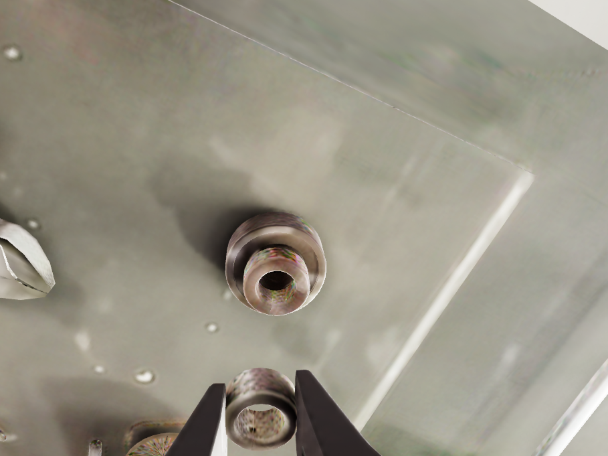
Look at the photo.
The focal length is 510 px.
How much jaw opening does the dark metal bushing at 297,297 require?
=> About 1.9 cm.
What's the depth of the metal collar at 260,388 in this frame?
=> About 10.4 cm.
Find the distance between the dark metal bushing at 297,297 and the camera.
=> About 14.5 cm.
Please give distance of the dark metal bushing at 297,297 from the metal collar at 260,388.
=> About 4.3 cm.
